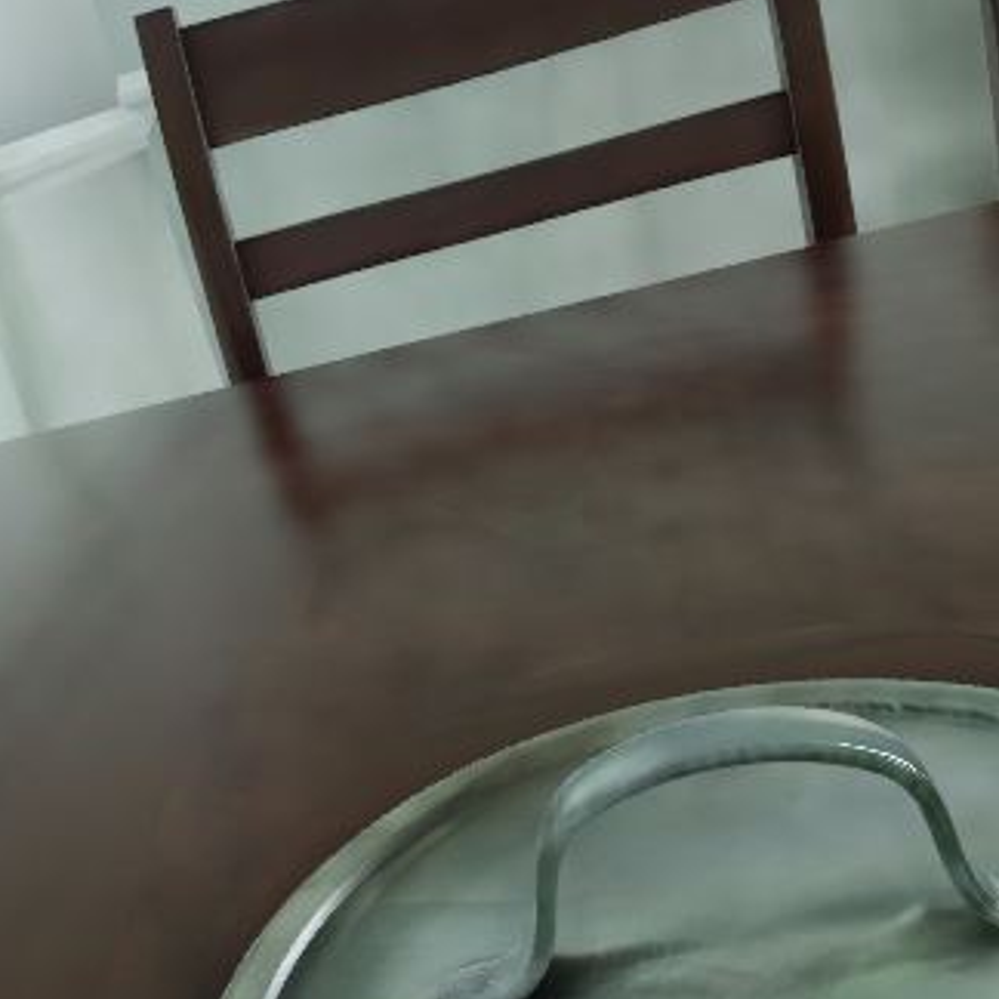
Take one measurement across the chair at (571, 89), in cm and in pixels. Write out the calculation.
Actual size ≈ 40.6 cm
Edge pixels: (175, 189), (822, 27)
Apparent size = √((822 - 175)² + (189 - 27)²) = 667 px
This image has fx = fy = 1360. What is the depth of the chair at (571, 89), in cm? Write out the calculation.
Depth = focal length · actual size / apparent size = 1360 · 40.6 / 667 = 82.8 cm
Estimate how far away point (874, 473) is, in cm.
40.3
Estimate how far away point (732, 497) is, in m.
0.41
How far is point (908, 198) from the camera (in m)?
1.19
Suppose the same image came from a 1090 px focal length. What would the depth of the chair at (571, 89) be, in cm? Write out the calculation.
Depth = focal length · actual size / apparent size = 1090 · 40.6 / 667 = 66.3 cm
